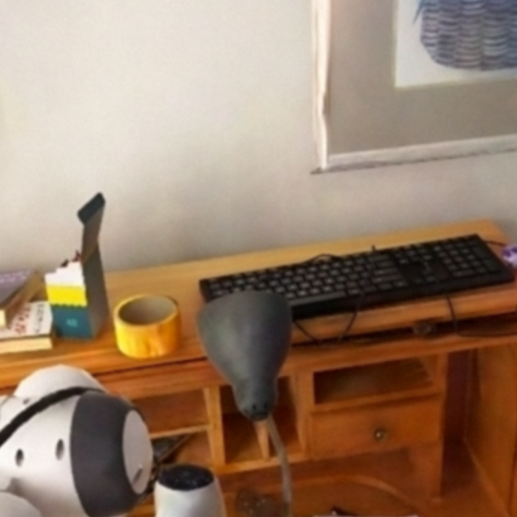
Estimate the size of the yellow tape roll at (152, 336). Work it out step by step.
Physical size ≈ 9.0 cm
Edges: (115, 330), (181, 321)
Apparent size = √((181 − 115)² + (330 − 321)²) = 67 px
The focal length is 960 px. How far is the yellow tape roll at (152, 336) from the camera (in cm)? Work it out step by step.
Distance = focal length × physical size ÷ apparent size = 960 × 9.0 ÷ 67 = 129.0 cm
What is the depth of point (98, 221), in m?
1.296
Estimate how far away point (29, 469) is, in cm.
73.5
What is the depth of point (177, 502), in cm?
113.0
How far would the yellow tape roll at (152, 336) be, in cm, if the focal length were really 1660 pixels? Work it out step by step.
Distance = focal length × physical size ÷ apparent size = 1660 × 9.0 ÷ 67 = 223.0 cm
